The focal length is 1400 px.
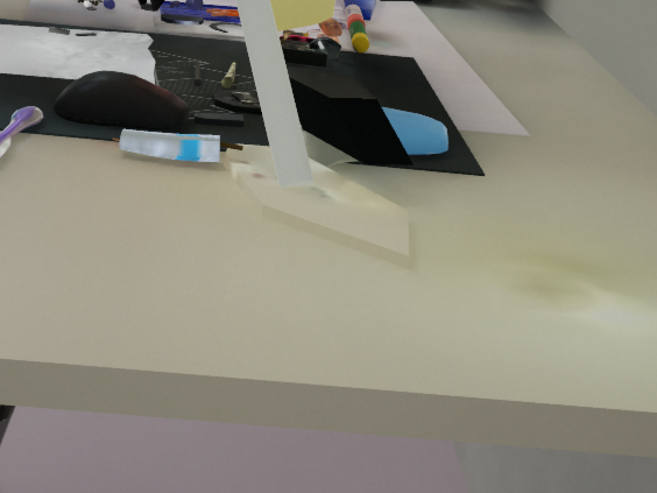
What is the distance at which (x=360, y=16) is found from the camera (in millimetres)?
1717

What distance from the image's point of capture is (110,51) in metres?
1.487

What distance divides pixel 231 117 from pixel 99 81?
131 mm

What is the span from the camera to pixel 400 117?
4.284 ft

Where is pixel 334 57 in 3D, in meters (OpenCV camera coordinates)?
(0.007, -0.210, 1.553)

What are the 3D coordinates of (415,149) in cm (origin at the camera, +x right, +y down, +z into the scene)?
(7.8, -8.8, 126.9)

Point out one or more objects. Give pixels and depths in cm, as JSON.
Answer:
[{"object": "white sheet", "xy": [0, 51], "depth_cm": 143.1}, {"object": "black computer mouse", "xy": [96, 92], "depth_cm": 123.6}]

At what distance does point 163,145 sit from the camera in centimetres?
117.2

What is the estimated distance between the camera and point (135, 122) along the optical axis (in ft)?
4.091

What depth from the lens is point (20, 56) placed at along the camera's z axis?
4.668 ft

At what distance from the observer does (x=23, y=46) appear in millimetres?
1464

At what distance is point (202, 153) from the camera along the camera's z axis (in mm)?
1175
